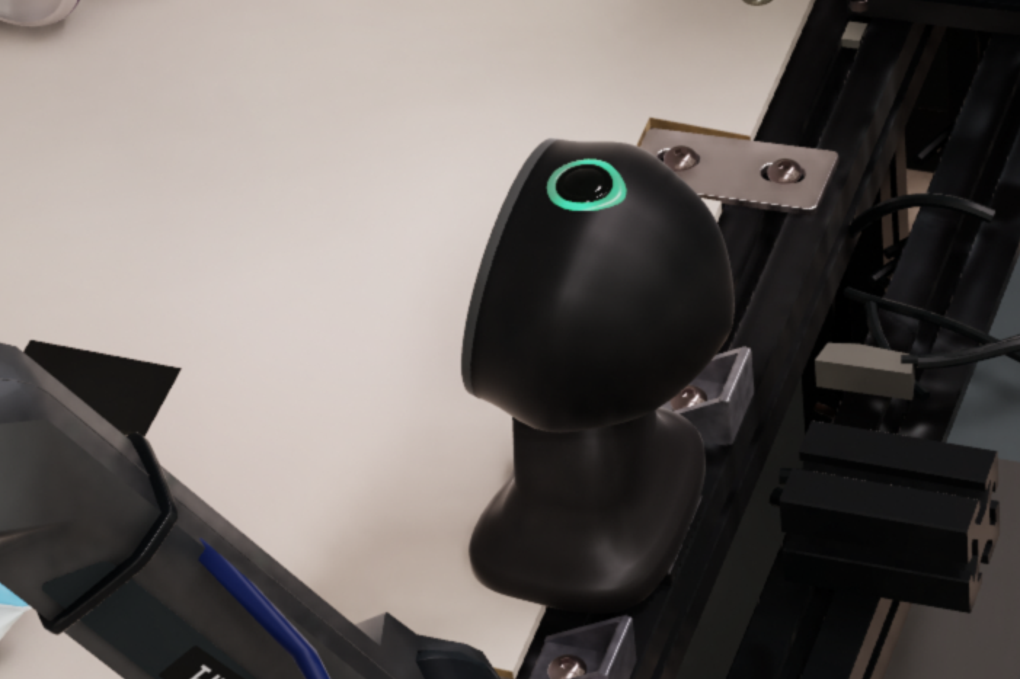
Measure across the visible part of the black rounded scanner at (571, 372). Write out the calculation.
Physical span ≈ 7.4 cm
Opposite edges: (461, 355), (682, 390)
Apparent span = sqrt((682 - 461)^2 + (390 - 355)^2) = 224 px
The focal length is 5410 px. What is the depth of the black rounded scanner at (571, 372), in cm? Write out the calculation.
Distance from the camera = focal length * physical span / apparent span = 5410 * 7.4 / 224 = 178.7 cm
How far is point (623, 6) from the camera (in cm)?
205.8
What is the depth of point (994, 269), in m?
1.945
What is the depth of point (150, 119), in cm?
203.4
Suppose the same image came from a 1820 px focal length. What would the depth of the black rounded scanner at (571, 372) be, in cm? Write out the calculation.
Distance from the camera = focal length * physical span / apparent span = 1820 * 7.4 / 224 = 60.1 cm
